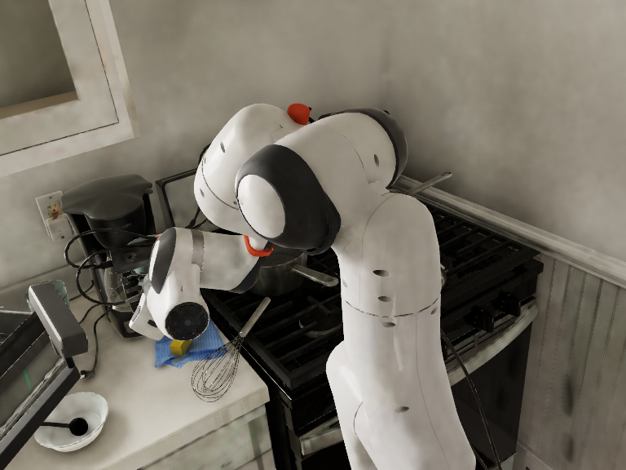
Looking at this photo, would you say the silver whisk at (244,333) is nearer to the camera than the surface at (233,294)? (Y/N)
Y

camera distance: the surface at (92,245) less than the surface at (116,139)? (Y/N)
N

how far away is the silver whisk at (244,333) from the grate at (300,374)
(in cm) Round it. Write numbers in words.
seventeen centimetres

Report the depth value at the grate at (300,374). (in cm) Round it. Write numbers in words.
one hundred eleven centimetres

Give me the range from the camera to the surface at (597,161). (in cm) Round it. Write numbers in words.
one hundred thirty-four centimetres

How far is the surface at (332,306) from me, looking through this camera in cm? Round it. Write numbers in words.
one hundred thirty-six centimetres

